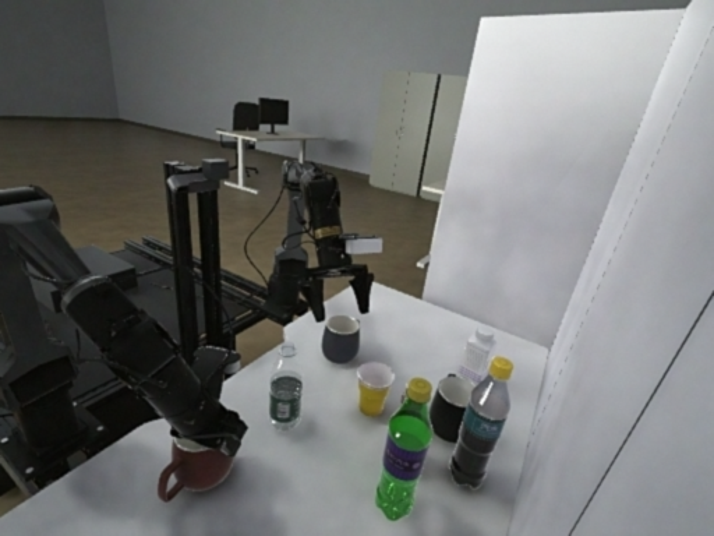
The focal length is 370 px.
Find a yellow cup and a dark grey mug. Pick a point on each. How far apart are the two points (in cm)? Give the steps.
Yellow cup: at (380, 376), depth: about 76.5 cm
Dark grey mug: at (336, 352), depth: about 85.3 cm
Gap across the image: about 9.8 cm
Depth gap = 85.3 - 76.5 = 8.8 cm
Total distance = sqrt(gap across the image^2 + depth gap^2) = sqrt(9.8^2 + 8.8^2) = 13.2 cm
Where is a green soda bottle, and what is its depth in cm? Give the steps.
Position in the image: (406, 437)
Edges: (384, 445), (426, 453)
Apparent span = sqrt((426 - 384)^2 + (453 - 445)^2) = 43 px
Actual span: about 5.7 cm
Distance from the camera = focal length * actual span / apparent span = 370 * 5.7 / 43 = 49.0 cm
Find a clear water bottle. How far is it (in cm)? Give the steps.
Position in the image: (287, 371)
Edges: (284, 431), (288, 340)
Apparent span = sqrt((288 - 284)^2 + (431 - 340)^2) = 91 px
Actual span: about 17.1 cm
Distance from the camera = focal length * actual span / apparent span = 370 * 17.1 / 91 = 69.5 cm
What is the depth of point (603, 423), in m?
0.293
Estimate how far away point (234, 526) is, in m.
0.529
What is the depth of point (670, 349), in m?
0.217
